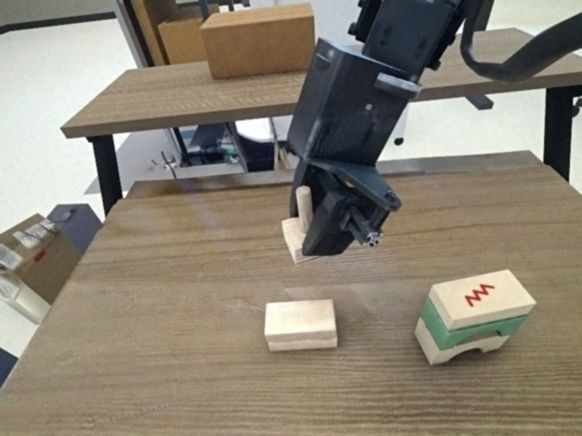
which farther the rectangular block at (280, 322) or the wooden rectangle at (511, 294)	The rectangular block.
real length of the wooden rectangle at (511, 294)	6.2 cm.
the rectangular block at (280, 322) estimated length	6.0 cm.
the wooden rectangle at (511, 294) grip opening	3.3 cm.
